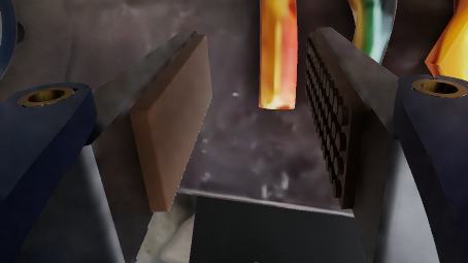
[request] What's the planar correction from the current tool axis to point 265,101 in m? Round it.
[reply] Shift it 0.00m right and 0.04m down.
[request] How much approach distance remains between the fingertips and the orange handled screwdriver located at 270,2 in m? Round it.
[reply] Roughly 0.08m ahead of the tips.
